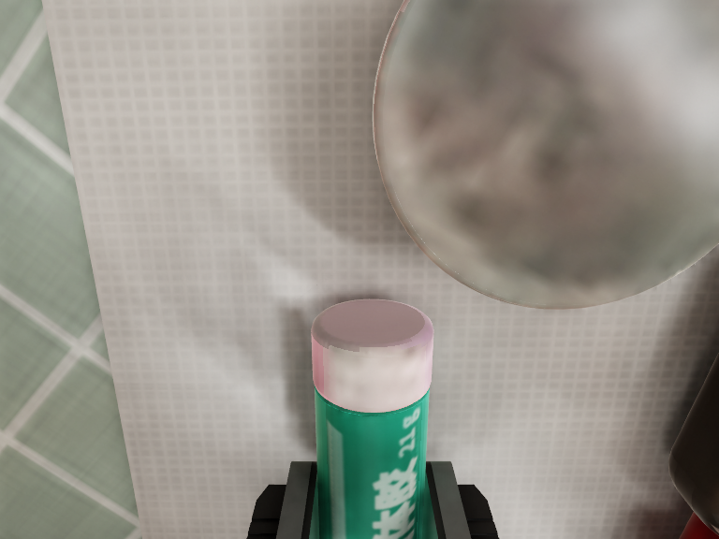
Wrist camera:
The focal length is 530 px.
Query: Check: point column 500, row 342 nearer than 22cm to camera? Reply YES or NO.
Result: YES
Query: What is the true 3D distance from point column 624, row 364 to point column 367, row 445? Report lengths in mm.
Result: 74mm
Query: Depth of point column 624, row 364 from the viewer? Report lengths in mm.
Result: 137mm
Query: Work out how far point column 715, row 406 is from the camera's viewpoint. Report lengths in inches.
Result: 5.0in
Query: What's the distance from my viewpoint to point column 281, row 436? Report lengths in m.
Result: 0.145m
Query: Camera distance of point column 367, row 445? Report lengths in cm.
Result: 10.9cm
